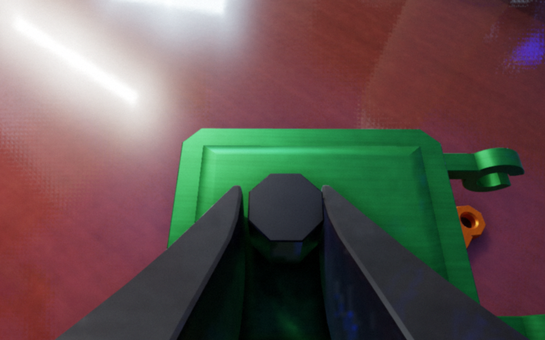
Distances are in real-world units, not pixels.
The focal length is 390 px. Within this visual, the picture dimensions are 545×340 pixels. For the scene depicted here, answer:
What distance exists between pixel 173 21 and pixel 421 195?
0.580 ft

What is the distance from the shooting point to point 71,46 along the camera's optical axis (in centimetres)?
20.5

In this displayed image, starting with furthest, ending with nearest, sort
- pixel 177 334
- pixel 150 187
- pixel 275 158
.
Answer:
pixel 150 187 → pixel 275 158 → pixel 177 334

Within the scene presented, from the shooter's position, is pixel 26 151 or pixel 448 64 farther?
pixel 448 64

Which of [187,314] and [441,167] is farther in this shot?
[441,167]

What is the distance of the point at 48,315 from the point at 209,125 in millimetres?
101

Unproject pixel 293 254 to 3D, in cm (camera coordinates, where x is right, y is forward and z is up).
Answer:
(0.5, 8.6, -1.9)

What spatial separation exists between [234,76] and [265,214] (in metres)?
0.137

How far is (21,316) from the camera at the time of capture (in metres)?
0.141

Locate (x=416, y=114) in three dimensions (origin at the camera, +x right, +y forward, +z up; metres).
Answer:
(0.075, 0.204, 0.029)

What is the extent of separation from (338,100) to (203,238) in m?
0.151

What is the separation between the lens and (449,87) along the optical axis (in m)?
0.216

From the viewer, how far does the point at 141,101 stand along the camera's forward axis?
0.630 ft

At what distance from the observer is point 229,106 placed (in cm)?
19.6

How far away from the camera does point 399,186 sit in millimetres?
102

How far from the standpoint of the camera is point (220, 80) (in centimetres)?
20.3

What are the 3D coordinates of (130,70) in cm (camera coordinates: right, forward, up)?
(-7.2, 20.1, 5.1)

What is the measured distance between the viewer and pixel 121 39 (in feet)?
0.692

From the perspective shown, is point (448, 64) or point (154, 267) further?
point (448, 64)

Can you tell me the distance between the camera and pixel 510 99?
0.216 m

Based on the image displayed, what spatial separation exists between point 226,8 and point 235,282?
0.196 metres

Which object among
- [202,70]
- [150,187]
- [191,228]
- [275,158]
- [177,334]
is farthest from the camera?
[202,70]

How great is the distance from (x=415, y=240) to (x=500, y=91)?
0.165 metres
